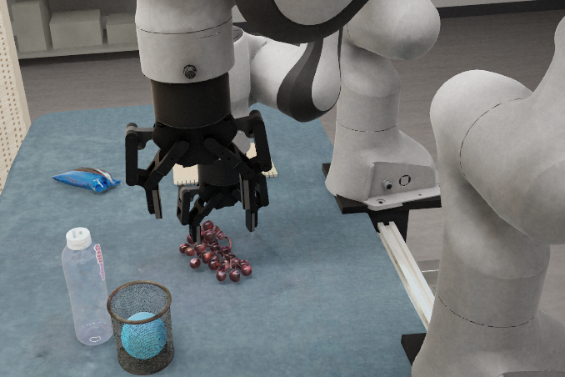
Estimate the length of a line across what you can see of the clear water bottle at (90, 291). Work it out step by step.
Physical size ≈ 5.2 cm
Endpoints: (69, 296), (106, 289)
Size in the image = √((106 - 69)² + (296 - 289)²) = 38 px
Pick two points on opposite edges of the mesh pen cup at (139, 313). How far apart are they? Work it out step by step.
Physical size ≈ 12.5 cm
Endpoints: (138, 280), (142, 375)
Size in the image = √((142 - 138)² + (375 - 280)²) = 95 px
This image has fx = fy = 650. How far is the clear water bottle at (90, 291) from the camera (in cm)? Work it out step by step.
Distance from the camera = focal length · physical size / size in the image = 650 · 5.2 / 38 = 88.9 cm
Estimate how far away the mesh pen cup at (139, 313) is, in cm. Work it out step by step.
Distance from the camera = focal length · physical size / size in the image = 650 · 12.5 / 95 = 85.5 cm
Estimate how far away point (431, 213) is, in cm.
250.8
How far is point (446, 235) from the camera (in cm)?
73.1
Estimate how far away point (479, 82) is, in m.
0.70
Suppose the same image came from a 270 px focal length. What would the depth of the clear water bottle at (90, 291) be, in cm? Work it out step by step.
Distance from the camera = focal length · physical size / size in the image = 270 · 5.2 / 38 = 36.9 cm
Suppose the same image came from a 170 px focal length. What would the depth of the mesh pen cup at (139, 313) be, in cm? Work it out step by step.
Distance from the camera = focal length · physical size / size in the image = 170 · 12.5 / 95 = 22.4 cm
